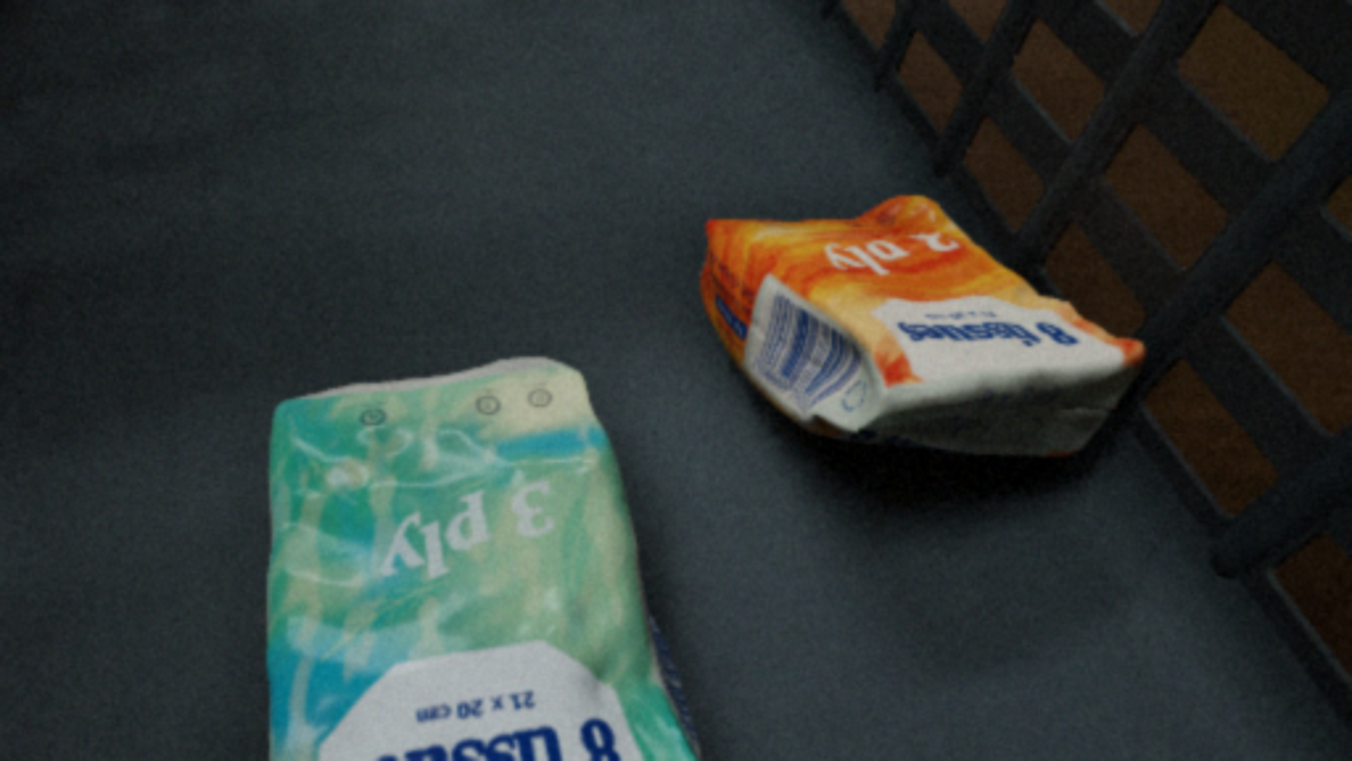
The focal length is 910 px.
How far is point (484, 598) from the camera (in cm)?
12.2
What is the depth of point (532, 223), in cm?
21.0
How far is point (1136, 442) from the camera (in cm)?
16.7
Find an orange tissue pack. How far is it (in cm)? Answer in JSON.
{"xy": [843, 360], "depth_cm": 15.5}
